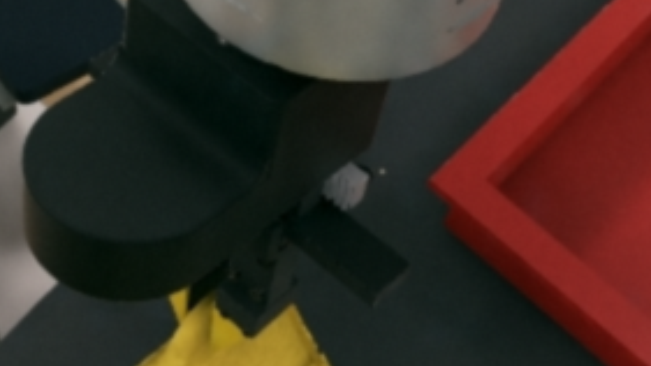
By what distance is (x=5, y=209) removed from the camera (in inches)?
56.16

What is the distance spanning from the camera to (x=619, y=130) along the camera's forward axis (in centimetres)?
81.2

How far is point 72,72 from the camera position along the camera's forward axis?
103.2cm

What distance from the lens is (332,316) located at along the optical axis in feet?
2.415

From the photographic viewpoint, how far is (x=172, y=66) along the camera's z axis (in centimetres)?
38.8

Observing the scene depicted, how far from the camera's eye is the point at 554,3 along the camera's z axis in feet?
2.805

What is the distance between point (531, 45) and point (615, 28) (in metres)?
0.071

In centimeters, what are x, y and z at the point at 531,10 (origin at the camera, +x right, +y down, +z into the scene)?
(13.3, -11.2, 85.0)

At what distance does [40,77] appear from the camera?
101.9cm

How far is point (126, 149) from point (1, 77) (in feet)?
2.203

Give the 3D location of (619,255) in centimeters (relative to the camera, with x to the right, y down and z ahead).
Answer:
(17.3, 4.3, 77.2)

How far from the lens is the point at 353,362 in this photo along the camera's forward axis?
28.55 inches

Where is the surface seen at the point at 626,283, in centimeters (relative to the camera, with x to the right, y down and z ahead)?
(17.5, 5.9, 76.4)

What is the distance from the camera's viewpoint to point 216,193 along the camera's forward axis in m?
0.383

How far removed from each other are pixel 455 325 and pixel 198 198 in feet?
1.269

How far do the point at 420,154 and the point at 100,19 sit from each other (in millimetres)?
369

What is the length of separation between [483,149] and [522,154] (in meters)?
0.049

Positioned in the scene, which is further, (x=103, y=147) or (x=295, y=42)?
(x=103, y=147)

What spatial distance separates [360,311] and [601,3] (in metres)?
0.276
